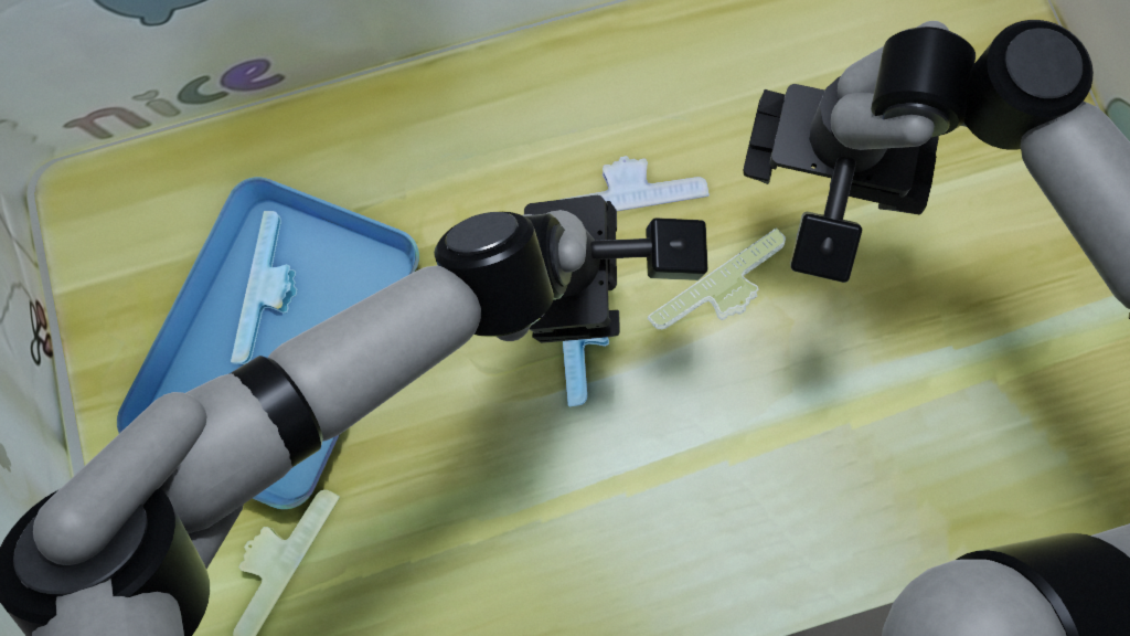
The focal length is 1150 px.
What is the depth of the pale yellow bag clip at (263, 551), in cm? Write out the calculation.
Real span ≈ 4.8 cm
Opposite edges: (247, 541), (295, 571)
Span in pixels = √((295 - 247)² + (571 - 541)²) = 57 px
Distance = focal length · real span / span in pixels = 1150 · 4.8 / 57 = 96.8 cm
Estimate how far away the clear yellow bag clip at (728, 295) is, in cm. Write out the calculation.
Real span ≈ 4.7 cm
Opposite edges: (712, 271), (741, 314)
Span in pixels = √((741 - 712)² + (314 - 271)²) = 52 px
Distance = focal length · real span / span in pixels = 1150 · 4.7 / 52 = 103.9 cm
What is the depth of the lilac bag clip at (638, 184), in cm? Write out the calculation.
Real span ≈ 4.5 cm
Opposite edges: (634, 159), (642, 207)
Span in pixels = √((642 - 634)² + (207 - 159)²) = 49 px
Distance = focal length · real span / span in pixels = 1150 · 4.5 / 49 = 105.6 cm
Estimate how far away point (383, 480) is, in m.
1.01
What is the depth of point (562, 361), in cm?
103.5
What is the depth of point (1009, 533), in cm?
98.5
